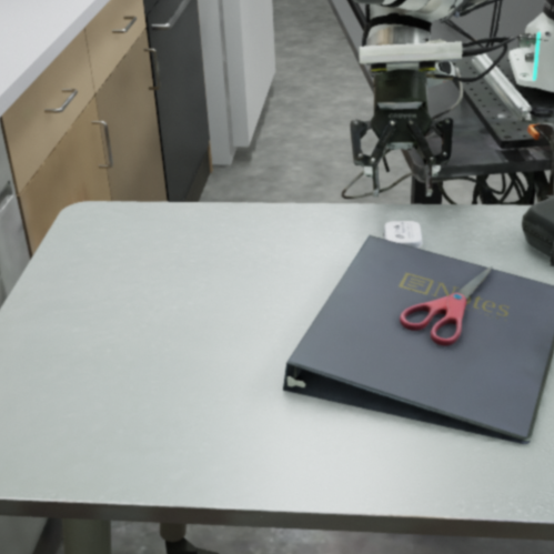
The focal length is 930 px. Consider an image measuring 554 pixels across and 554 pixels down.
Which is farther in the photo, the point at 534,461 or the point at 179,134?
the point at 179,134

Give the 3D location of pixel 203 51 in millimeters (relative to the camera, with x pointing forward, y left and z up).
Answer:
(3037, 239, 735)

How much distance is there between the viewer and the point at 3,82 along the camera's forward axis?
1.489 meters

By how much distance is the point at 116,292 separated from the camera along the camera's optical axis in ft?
3.886

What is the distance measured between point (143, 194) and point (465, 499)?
1628mm

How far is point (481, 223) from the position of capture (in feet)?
4.246

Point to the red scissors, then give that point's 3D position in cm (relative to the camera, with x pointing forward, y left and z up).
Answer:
(459, 300), at (108.2, -21.3, -2.7)

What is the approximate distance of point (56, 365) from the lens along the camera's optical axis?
1.058 m

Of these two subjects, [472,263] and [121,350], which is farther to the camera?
[472,263]

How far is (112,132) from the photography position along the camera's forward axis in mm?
2076

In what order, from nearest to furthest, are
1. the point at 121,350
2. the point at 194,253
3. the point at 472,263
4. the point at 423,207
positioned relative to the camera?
the point at 121,350, the point at 472,263, the point at 194,253, the point at 423,207

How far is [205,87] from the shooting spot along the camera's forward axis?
3.102 meters

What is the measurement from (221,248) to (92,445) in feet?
1.328

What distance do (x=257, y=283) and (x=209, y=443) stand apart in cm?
30.1

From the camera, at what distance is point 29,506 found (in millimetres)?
885

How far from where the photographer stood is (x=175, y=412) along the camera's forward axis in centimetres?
98.0

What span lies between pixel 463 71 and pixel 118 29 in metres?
0.851

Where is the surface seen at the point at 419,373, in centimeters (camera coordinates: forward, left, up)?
(98.2, -15.1, -10.2)

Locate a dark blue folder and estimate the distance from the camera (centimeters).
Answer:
[440, 380], 97.6 centimeters
